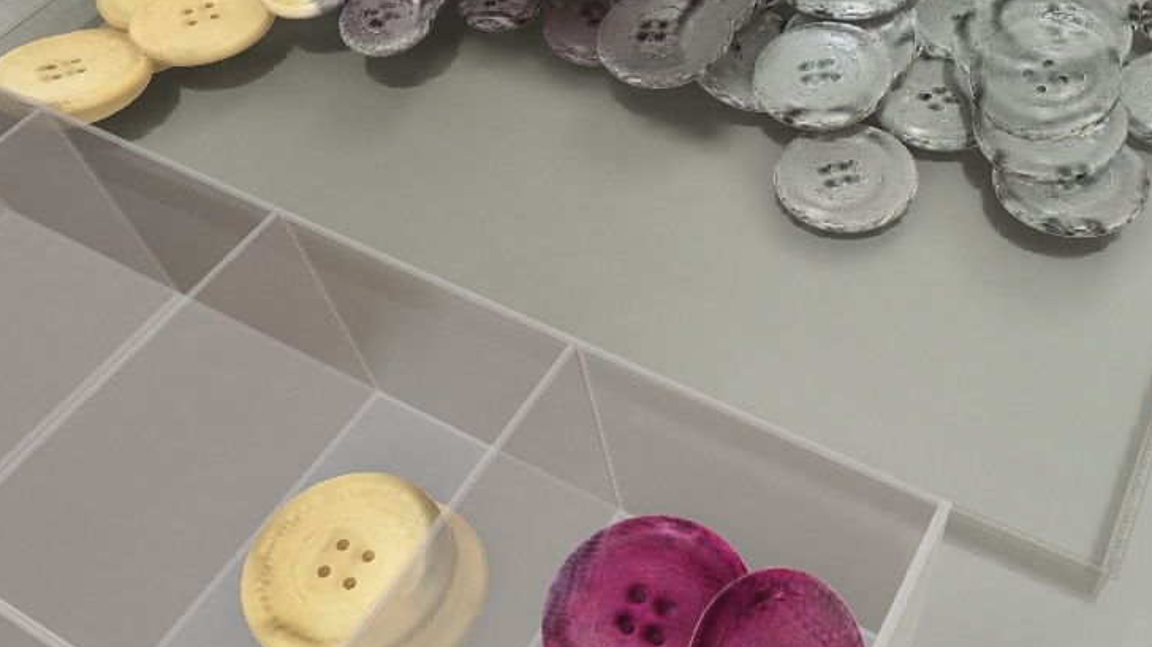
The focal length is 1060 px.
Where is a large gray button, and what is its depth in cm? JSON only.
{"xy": [831, 190], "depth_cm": 19.7}
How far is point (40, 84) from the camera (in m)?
0.208
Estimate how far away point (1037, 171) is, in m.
0.185
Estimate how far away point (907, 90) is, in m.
0.212
